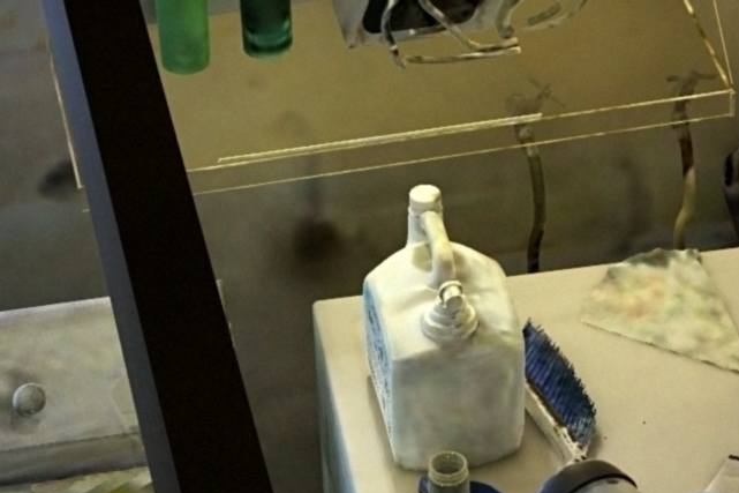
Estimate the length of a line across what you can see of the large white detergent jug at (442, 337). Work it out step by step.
Real size ≈ 29.4 cm
Endpoints: (418, 221), (470, 466)
Size in the image = √((470 - 418)² + (466 - 221)²) = 250 px
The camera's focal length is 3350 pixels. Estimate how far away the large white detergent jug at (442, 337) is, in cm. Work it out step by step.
Distance from the camera = focal length × real size / size in the image = 3350 × 29.4 / 250 = 394.0 cm
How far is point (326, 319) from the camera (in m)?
4.183
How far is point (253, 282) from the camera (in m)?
4.511
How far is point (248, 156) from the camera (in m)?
3.977
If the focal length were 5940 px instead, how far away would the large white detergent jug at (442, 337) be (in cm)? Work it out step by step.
Distance from the camera = focal length × real size / size in the image = 5940 × 29.4 / 250 = 698.5 cm
